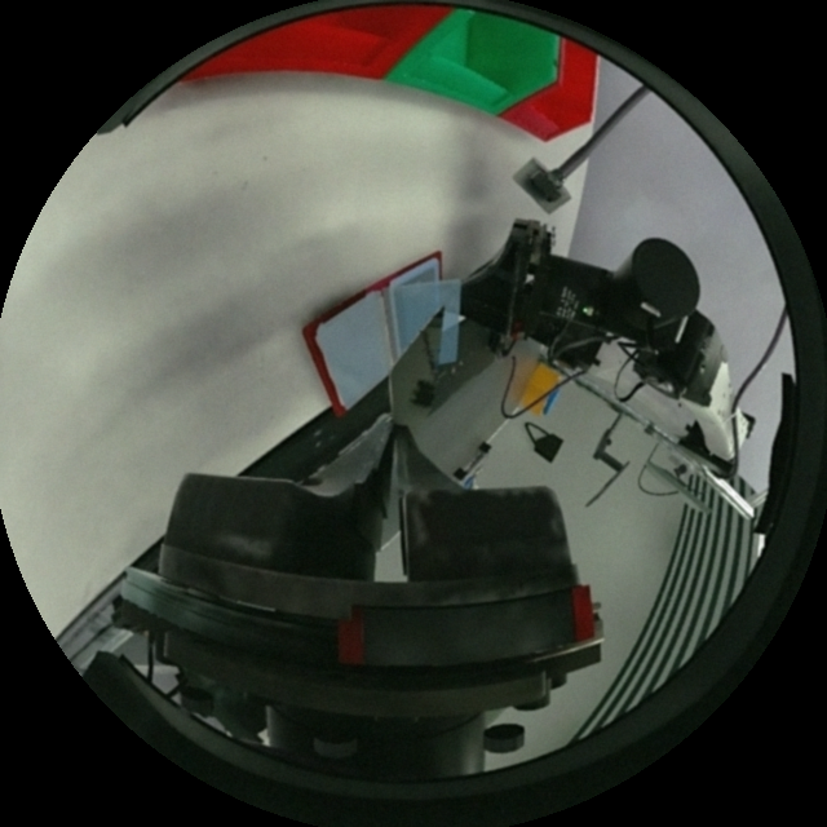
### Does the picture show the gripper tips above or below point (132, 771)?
The gripper tips appear above point (132, 771) in the picture.

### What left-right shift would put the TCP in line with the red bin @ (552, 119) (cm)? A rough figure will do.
Seen from the wrist camera, the red bin @ (552, 119) is offset from the fingertips by 16 centimeters to the right.

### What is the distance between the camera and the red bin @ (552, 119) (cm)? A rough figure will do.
The depth of the red bin @ (552, 119) is 17 centimeters.

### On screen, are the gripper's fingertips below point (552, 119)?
Yes.

